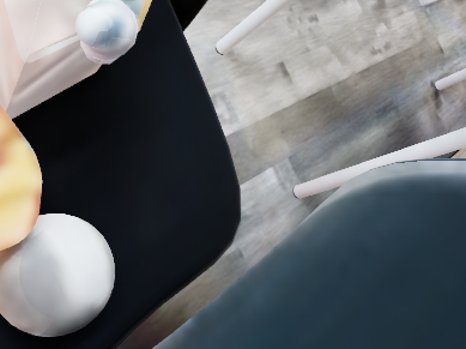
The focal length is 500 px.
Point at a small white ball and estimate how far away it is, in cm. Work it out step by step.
Location: (35, 288)
Opposite edges: (5, 318), (102, 237)
Apparent size = √((102 − 5)² + (318 − 237)²) = 126 px
True size ≈ 6.7 cm
Distance from the camera = focal length × true size / apparent size = 500 × 6.7 / 126 = 26.6 cm
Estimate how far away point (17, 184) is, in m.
0.261
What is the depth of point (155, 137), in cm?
38.3
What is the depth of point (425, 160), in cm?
25.0
